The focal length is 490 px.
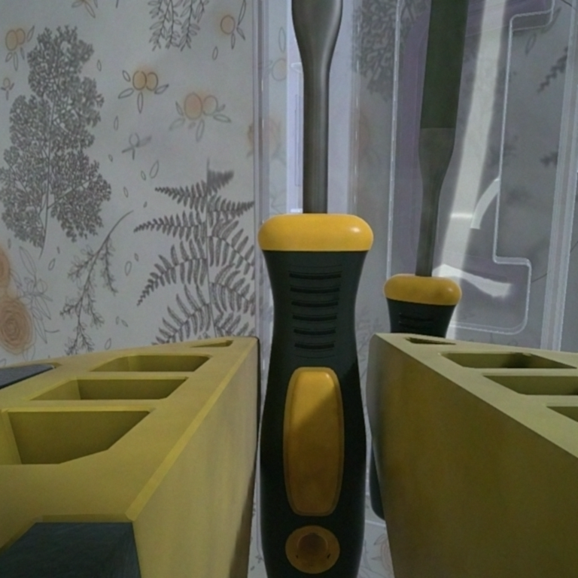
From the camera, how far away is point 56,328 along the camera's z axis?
0.317 metres

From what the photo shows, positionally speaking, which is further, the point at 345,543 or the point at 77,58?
the point at 77,58

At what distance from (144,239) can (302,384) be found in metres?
0.231

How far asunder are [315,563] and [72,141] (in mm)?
283

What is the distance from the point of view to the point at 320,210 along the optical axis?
73 millimetres

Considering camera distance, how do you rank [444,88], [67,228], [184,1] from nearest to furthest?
[444,88] < [184,1] < [67,228]

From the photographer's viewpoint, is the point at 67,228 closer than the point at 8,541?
No

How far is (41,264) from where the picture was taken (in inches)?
12.34

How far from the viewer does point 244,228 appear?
0.257 metres

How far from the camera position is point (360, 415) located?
7.3 cm

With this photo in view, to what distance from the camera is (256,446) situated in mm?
76

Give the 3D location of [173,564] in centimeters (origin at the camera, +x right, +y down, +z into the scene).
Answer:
(-0.6, 1.5, 2.7)

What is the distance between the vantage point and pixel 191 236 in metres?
0.270

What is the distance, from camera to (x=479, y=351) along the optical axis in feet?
0.197

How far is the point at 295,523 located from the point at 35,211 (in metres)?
0.296

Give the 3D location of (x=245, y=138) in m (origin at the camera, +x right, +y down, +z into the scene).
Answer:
(-0.022, -0.076, 0.249)

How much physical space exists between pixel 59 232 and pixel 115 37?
11.9cm
